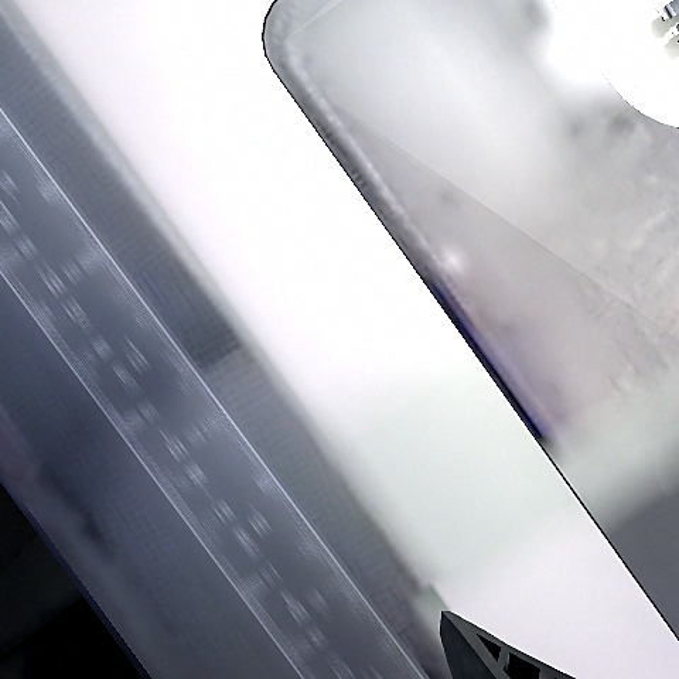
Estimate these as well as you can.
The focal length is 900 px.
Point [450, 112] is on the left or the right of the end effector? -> right
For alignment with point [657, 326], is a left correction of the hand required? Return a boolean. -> false
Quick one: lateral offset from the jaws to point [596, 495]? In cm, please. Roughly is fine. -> right 10
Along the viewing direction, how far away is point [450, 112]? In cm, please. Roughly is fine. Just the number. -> 23
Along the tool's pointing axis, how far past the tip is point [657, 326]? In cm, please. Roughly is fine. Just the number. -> 9
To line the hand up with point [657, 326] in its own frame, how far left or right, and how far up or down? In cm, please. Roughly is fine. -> right 11, up 3
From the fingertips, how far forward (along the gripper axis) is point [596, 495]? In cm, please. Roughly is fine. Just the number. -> 7
